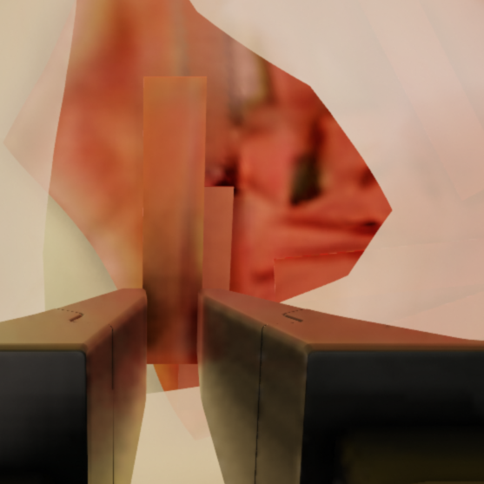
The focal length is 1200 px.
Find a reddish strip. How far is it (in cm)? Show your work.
Pixel: (181, 179)
Endpoints: (173, 364), (175, 76)
Size in the image = √((175 - 173)² + (364 - 76)²) = 288 px
True size ≈ 4.9 cm
Depth = focal length × true size / size in the image = 1200 × 4.9 / 288 = 20.4 cm
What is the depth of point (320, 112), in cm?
23.7
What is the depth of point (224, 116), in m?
0.237
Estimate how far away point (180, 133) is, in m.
0.188
